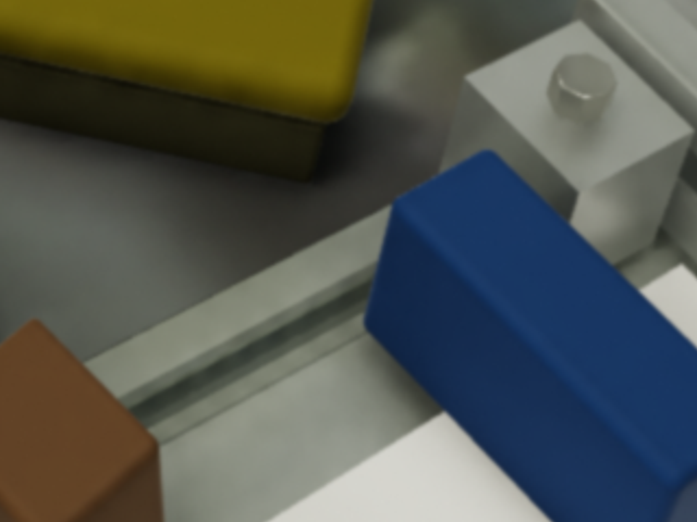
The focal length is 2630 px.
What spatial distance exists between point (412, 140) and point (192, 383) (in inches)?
2.32

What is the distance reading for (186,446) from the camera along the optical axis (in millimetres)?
386

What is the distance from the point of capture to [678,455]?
353 mm

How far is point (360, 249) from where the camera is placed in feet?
1.36

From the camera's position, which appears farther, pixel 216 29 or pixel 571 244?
pixel 216 29

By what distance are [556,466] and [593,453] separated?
0.033ft

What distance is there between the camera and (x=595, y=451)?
361 mm

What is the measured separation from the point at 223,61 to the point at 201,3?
12mm

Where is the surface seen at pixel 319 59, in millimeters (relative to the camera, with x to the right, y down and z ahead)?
(-4, -31, 403)

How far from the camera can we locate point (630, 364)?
362 mm

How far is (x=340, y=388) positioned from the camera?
0.40m

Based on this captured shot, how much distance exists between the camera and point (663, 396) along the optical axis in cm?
35.9

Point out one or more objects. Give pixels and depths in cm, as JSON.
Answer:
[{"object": "blue block", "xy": [552, 401], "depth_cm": 36.4}, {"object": "brown block", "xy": [31, 453], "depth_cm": 34.0}]

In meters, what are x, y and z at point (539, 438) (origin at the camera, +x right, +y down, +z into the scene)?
(0.027, 0.025, 0.371)

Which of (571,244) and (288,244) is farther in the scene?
(288,244)

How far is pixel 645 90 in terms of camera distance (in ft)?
1.33

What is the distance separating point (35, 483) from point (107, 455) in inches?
0.40

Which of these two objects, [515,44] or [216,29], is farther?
[515,44]
